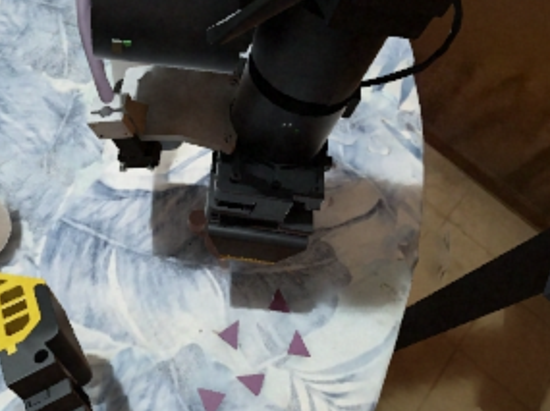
pixel (112, 359) z-depth:
38.8 cm.
pixel (184, 319) distance from lens:
40.9 cm.
pixel (448, 234) compared to pixel (182, 317), nearer:
Pixel (182, 317).
depth at pixel (346, 313):
43.6 cm.
distance camera to pixel (107, 66):
48.8 cm.
